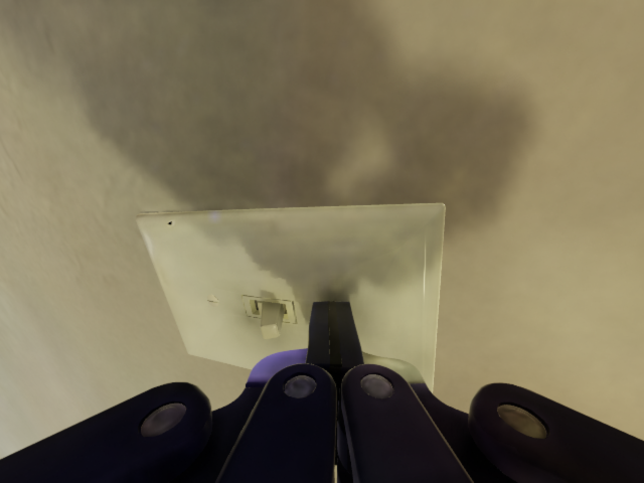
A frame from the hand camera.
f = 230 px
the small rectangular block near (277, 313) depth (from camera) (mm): 87
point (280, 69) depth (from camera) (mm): 67
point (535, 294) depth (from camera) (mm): 64
